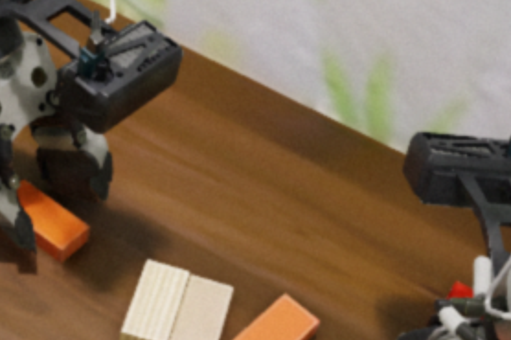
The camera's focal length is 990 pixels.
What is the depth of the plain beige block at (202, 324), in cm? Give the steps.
Physical span ≈ 3.0 cm
Edges: (176, 316), (222, 330)
Span in the image = √((222 − 176)² + (330 − 316)²) = 48 px
Depth = focal length × physical span ÷ span in the image = 990 × 3.0 ÷ 48 = 61.9 cm
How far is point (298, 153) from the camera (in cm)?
75.1
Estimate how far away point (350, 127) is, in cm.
78.0
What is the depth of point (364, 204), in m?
0.727
